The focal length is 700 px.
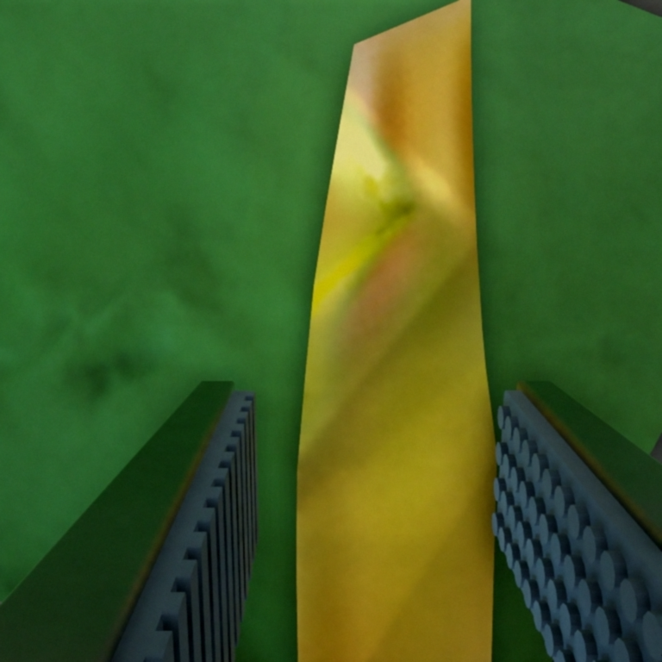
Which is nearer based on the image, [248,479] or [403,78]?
[248,479]

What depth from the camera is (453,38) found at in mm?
113

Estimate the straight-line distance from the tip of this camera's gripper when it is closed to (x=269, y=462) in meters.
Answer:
0.033

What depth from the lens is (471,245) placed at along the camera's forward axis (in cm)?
10.9

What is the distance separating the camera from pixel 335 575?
0.327 feet

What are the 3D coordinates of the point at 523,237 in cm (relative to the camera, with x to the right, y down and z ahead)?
(3.6, -1.8, 13.2)

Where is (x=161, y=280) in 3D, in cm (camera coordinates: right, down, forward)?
(-3.0, -0.9, 12.3)

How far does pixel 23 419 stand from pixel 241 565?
6.0 centimetres

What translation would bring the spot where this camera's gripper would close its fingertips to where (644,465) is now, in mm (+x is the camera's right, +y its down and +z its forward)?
(24, -6, -28)

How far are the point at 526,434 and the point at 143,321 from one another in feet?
0.230

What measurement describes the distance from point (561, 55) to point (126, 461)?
110 mm

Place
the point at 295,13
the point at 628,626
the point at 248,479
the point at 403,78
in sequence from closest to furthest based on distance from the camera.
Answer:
the point at 628,626
the point at 248,479
the point at 403,78
the point at 295,13

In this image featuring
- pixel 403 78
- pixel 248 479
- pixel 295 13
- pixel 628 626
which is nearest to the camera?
pixel 628 626

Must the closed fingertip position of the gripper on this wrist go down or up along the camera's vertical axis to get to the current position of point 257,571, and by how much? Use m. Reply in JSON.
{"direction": "down", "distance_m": 0.023}

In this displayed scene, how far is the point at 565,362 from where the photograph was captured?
0.129 metres

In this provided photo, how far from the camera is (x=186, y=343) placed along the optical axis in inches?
4.93

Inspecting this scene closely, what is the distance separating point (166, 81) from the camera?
0.430 feet

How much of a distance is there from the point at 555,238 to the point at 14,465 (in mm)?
105

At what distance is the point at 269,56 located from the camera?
0.131 metres

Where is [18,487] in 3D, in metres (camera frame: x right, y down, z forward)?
(-0.054, 0.027, 0.121)

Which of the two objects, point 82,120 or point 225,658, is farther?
point 82,120

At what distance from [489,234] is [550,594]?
0.246 feet

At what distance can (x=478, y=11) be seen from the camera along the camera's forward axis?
5.32 inches

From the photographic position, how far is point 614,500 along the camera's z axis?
0.207 feet

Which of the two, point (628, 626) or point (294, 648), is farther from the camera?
point (294, 648)

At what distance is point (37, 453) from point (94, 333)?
0.91 inches

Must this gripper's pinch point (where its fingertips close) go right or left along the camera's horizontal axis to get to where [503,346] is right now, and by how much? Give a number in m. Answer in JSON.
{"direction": "right", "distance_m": 0.025}
